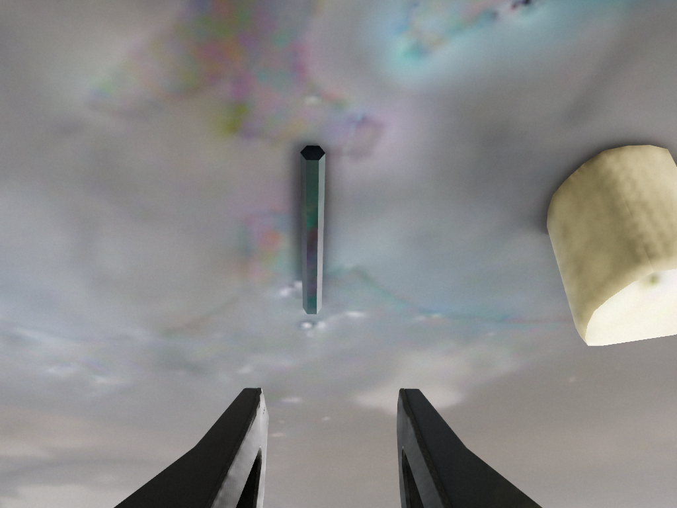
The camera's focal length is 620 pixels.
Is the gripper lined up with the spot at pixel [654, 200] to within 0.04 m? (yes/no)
no

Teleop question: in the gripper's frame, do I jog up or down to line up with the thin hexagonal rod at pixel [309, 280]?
down

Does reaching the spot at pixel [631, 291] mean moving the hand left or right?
right

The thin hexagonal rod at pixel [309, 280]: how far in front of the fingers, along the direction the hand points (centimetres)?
9.1

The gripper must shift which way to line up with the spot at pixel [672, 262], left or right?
right

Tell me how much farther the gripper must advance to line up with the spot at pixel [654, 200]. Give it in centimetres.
5.2

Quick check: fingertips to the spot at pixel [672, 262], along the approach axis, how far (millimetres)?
31

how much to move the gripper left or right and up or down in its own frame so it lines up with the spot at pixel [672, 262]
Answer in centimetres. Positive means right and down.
[9.3, -2.4]

